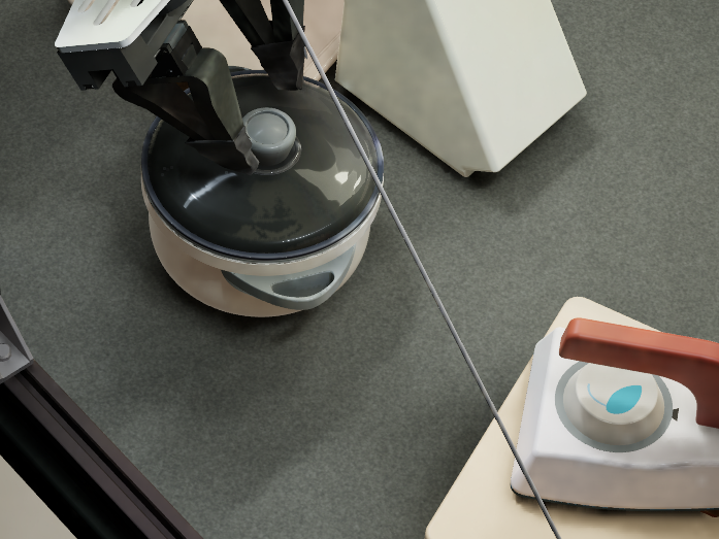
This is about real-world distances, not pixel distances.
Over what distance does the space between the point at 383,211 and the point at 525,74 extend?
9.8cm

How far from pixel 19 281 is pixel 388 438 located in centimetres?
19.7

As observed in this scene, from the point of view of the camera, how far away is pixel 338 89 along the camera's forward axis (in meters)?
1.456

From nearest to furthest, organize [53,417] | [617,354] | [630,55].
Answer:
[617,354], [53,417], [630,55]

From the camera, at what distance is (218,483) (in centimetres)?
130.5

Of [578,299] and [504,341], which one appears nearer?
[578,299]

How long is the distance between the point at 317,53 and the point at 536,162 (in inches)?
5.12

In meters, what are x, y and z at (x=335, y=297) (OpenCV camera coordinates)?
(-0.012, 0.014, 1.375)

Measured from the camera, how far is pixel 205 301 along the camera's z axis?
4.438 ft

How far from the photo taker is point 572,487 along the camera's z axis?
116.7 centimetres

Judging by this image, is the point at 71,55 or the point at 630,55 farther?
the point at 630,55

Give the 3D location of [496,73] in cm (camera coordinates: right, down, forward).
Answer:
(6.7, -9.6, 138.7)

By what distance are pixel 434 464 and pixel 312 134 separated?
167mm

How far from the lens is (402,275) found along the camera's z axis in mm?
1385

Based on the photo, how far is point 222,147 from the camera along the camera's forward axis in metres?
1.284

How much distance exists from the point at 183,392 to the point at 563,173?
0.236 meters

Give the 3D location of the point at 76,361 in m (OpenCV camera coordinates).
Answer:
(-0.134, 0.044, 1.342)

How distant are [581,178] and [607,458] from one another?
297 millimetres

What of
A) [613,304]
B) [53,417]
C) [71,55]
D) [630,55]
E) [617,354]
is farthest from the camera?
[630,55]

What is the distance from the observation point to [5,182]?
4.608 ft

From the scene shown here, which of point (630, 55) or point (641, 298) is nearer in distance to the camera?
point (641, 298)

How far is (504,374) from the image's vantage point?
1353 millimetres

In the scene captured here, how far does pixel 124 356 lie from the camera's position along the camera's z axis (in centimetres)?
134.6
